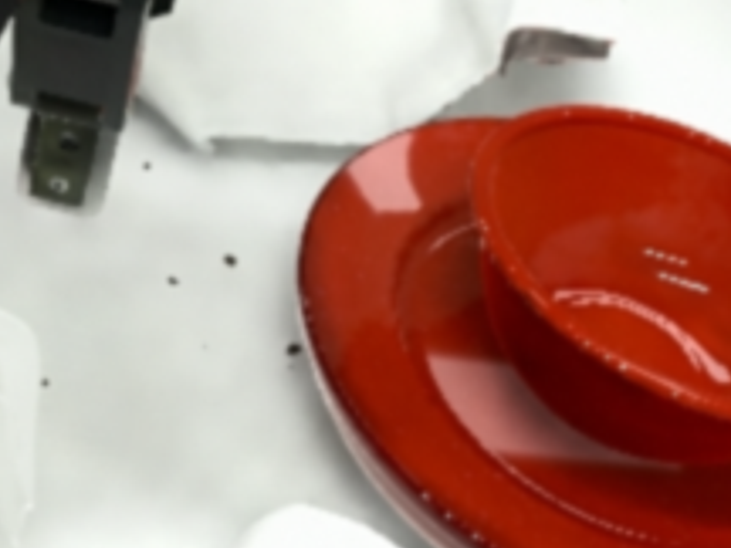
Q1. Which one is closer to the lens, the spot at (x=465, y=279) or the white towel near (x=387, y=15), in this image? Answer in a sentence.
A1. Of the spot at (x=465, y=279) and the white towel near (x=387, y=15), the lower depth value goes to the spot at (x=465, y=279).

Q2. Checking: how far is the red bowl near (x=675, y=360) from my camera right now? Answer in a sentence.
A2. As far as I can tell, the red bowl near (x=675, y=360) is 20.1 in from the camera.

Q3. For the spot at (x=556, y=69) and the spot at (x=103, y=488), how much farther from the camera is the first? Answer in a sentence.
A3. Relative to the camera, the spot at (x=556, y=69) is deeper than the spot at (x=103, y=488) by 11.2 in.

Q4. From where this photo was taken, how far away is the spot at (x=695, y=214)? Answer in a sentence.
A4. As far as I can tell, the spot at (x=695, y=214) is 21.1 in from the camera.

Q5. The spot at (x=123, y=52) is how far from the camera? Answer in a sentence.
A5. The image puts the spot at (x=123, y=52) at a depth of 10.1 in.

Q6. What's the distance to the spot at (x=38, y=454) from the camera position? Answer in a sentence.
A6. The range from the camera to the spot at (x=38, y=454) is 16.3 in.

